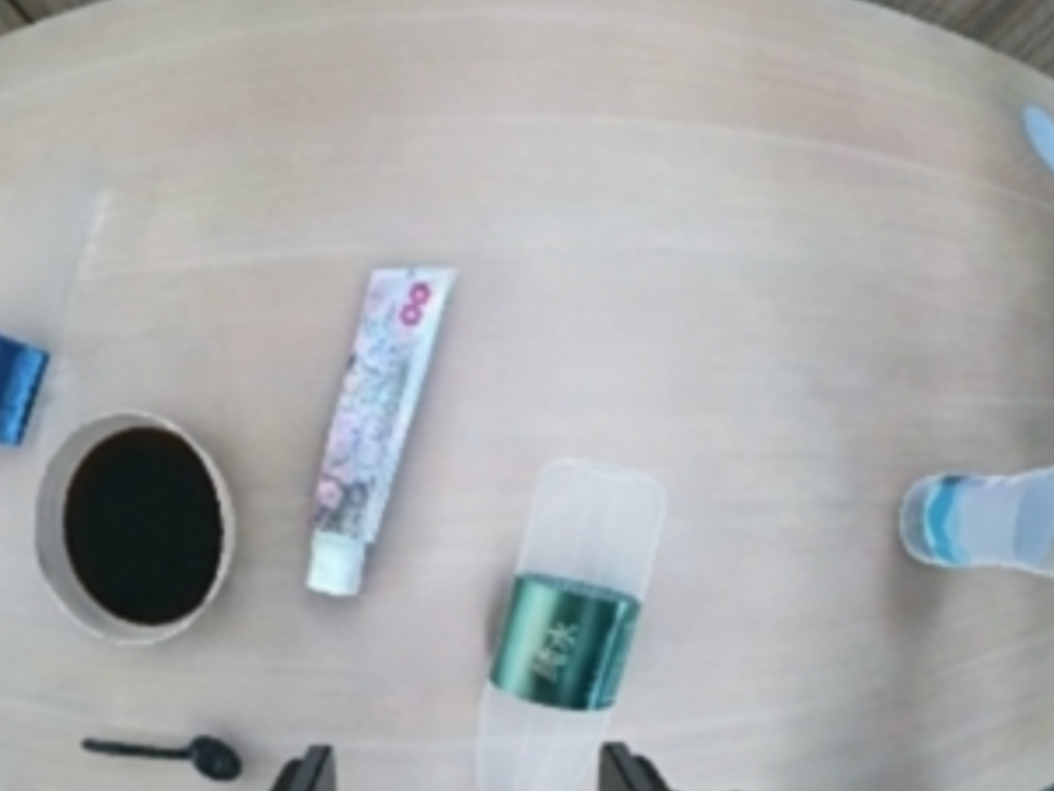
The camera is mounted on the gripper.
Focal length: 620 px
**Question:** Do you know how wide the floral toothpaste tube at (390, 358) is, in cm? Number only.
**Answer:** 3.8

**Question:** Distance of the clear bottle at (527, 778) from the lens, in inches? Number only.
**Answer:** 10.3

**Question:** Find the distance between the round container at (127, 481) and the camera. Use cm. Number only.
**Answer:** 30.1

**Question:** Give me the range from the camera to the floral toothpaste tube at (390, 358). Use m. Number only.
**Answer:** 0.321

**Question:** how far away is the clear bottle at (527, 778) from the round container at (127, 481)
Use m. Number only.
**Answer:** 0.251

